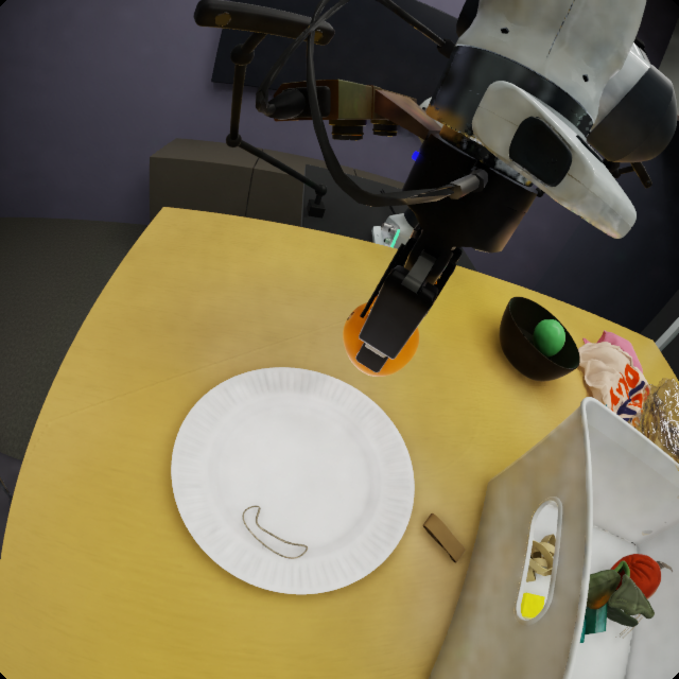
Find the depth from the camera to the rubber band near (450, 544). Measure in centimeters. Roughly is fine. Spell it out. Twenty-six centimetres.
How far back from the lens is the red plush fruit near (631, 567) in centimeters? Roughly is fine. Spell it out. Twenty-two centimetres.
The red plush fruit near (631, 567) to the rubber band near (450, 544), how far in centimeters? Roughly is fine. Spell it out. Twenty-eight centimetres.
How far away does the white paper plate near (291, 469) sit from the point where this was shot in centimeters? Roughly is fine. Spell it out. Twenty-nine centimetres.
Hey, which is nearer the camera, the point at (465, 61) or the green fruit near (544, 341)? The point at (465, 61).
